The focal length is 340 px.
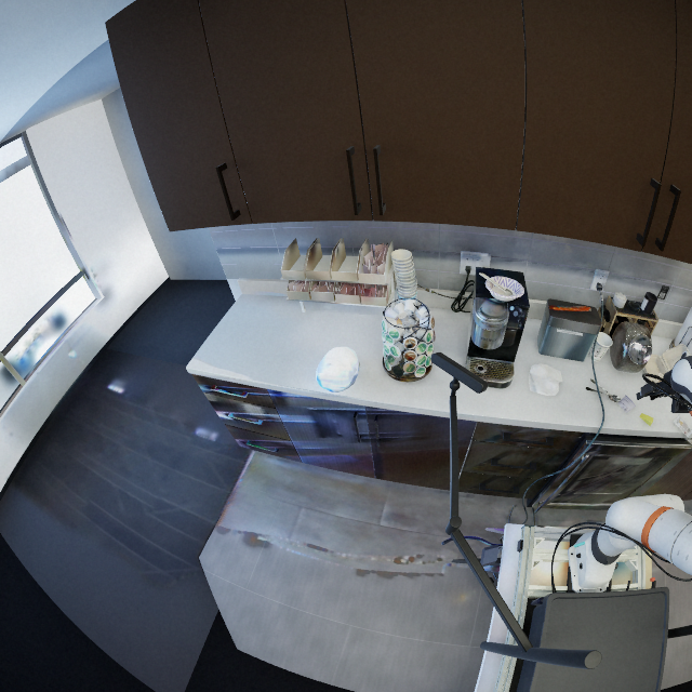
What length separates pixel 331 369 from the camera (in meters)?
1.287

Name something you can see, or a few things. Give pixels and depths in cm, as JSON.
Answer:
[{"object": "cabinet drawer", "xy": [266, 398], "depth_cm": 154.9}, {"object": "tea packet organizer", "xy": [348, 270], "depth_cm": 146.9}]

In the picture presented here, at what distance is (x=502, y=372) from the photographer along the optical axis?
4.122 ft

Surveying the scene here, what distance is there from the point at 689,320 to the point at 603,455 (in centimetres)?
82.0

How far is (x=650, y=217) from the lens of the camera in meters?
0.682

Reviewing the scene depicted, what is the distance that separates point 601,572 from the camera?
0.666 m

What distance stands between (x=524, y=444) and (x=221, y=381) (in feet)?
4.593

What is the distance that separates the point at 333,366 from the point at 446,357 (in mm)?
511

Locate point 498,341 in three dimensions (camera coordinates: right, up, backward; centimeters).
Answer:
(53.1, 1.7, -111.3)

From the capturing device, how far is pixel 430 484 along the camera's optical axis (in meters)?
1.725

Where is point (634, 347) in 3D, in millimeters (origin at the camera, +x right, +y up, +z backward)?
(1197, -7, -1077)

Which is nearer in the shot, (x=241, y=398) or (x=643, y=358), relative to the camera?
(x=643, y=358)

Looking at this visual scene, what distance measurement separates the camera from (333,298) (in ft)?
4.931

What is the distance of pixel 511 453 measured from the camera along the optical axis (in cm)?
132.2

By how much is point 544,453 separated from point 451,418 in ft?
2.477

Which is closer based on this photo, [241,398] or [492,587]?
[492,587]

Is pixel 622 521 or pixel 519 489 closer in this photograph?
pixel 622 521

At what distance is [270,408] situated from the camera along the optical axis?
1603 mm
